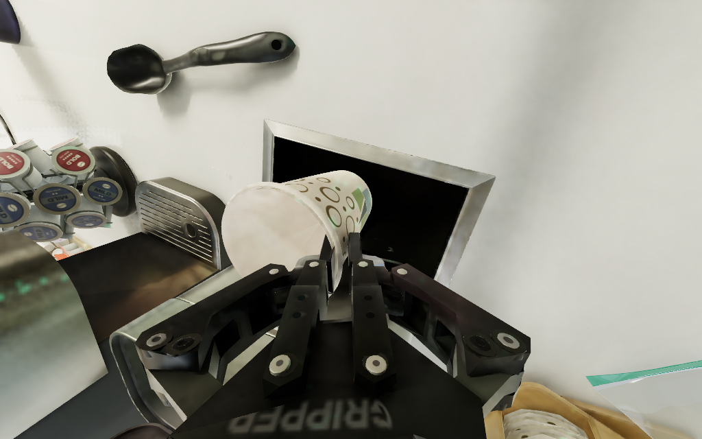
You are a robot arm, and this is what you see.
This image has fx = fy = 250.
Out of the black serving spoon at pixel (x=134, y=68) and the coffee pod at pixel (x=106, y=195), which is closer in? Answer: black serving spoon
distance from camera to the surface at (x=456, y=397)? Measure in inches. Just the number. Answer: 2.7
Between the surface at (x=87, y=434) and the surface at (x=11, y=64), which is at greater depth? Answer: surface at (x=11, y=64)
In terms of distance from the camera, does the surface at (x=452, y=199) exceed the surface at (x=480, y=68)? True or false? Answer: true
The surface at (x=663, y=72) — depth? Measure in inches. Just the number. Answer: 7.4
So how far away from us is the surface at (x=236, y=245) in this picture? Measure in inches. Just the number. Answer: 7.2
